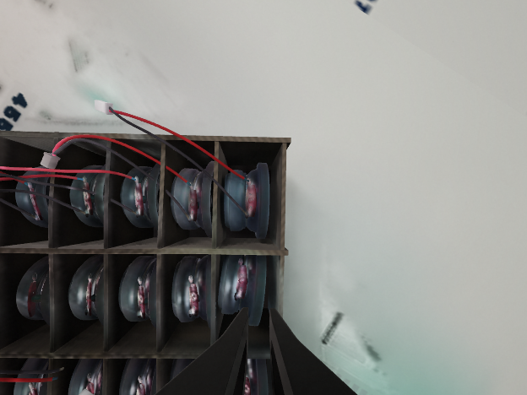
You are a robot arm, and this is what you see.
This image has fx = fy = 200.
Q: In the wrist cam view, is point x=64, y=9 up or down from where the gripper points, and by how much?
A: up by 0.213 m
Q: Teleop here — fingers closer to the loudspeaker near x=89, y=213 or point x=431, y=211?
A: the loudspeaker near x=89, y=213
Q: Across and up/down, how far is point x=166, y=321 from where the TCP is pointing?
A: left by 0.057 m, down by 0.015 m
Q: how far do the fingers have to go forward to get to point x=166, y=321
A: approx. 0.011 m
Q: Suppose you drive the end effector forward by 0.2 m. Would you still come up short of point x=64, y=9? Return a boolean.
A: false
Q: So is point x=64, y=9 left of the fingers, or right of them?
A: left
